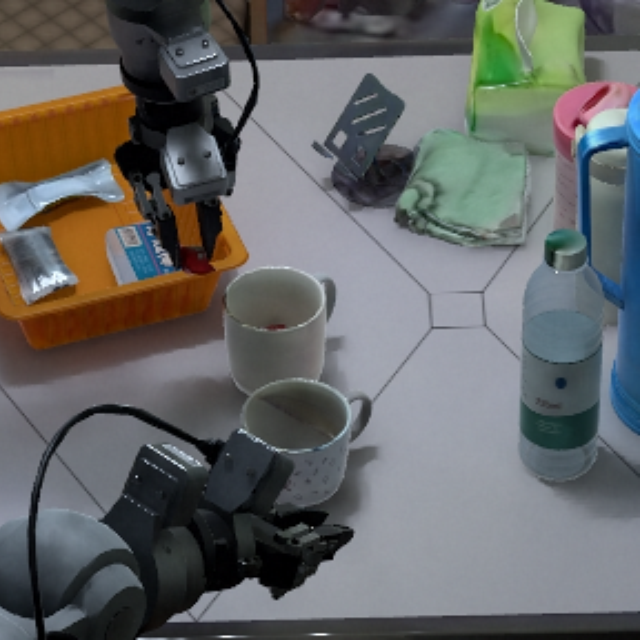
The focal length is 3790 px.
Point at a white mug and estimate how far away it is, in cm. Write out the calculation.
Position in the image: (241, 307)
Edges: (225, 331), (326, 331)
Size in pixels = 326 − 225 = 101 px
Real size ≈ 7.8 cm
Distance from the camera = focal length × real size ÷ size in pixels = 3790 × 7.8 ÷ 101 = 292.7 cm
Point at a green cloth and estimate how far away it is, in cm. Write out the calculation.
Position in the image: (494, 187)
Edges: (409, 178), (528, 201)
Size in pixels = √((528 − 409)² + (201 − 178)²) = 121 px
Real size ≈ 9.9 cm
Distance from the camera = focal length × real size ÷ size in pixels = 3790 × 9.9 ÷ 121 = 310.1 cm
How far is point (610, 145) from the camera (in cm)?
275.9
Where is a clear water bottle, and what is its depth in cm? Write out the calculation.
Position in the image: (570, 414)
Edges: (520, 366), (602, 369)
Size in pixels = √((602 − 520)² + (369 − 366)²) = 82 px
Real size ≈ 6.0 cm
Distance from the camera = focal length × real size ÷ size in pixels = 3790 × 6.0 ÷ 82 = 277.3 cm
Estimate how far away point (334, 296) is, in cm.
298.0
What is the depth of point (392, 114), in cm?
309.7
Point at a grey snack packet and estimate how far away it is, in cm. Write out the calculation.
Position in the image: (36, 274)
Edges: (13, 269), (57, 249)
Size in pixels = √((57 − 13)² + (269 − 249)²) = 48 px
Real size ≈ 4.0 cm
Distance from the camera = focal length × real size ÷ size in pixels = 3790 × 4.0 ÷ 48 = 315.8 cm
